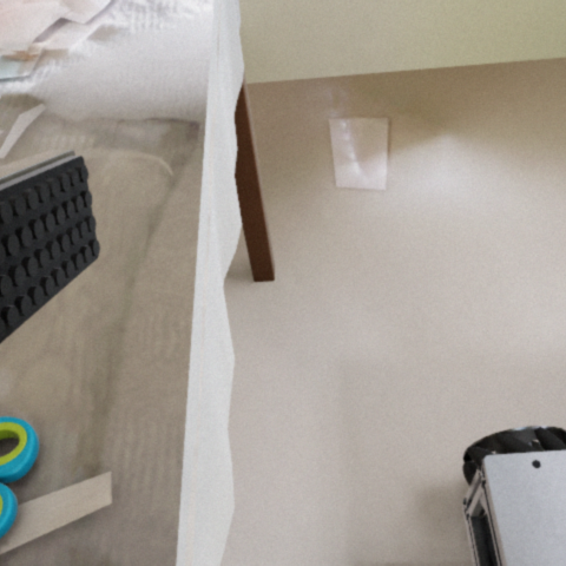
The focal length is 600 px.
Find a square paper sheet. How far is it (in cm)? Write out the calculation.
Location: (363, 163)
Endpoints: (332, 153), (387, 153)
Apparent span = 387 - 332 = 55 px
Physical span ≈ 14.1 cm
Distance = focal length · physical span / apparent span = 600 · 14.1 / 55 = 153.8 cm
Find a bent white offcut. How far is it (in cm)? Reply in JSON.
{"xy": [31, 116], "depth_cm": 42.7}
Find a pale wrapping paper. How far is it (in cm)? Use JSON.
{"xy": [8, 65], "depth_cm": 46.8}
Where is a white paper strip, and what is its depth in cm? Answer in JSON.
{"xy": [54, 504], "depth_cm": 25.5}
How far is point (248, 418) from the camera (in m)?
1.085
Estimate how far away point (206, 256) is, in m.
0.385
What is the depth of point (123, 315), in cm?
32.0
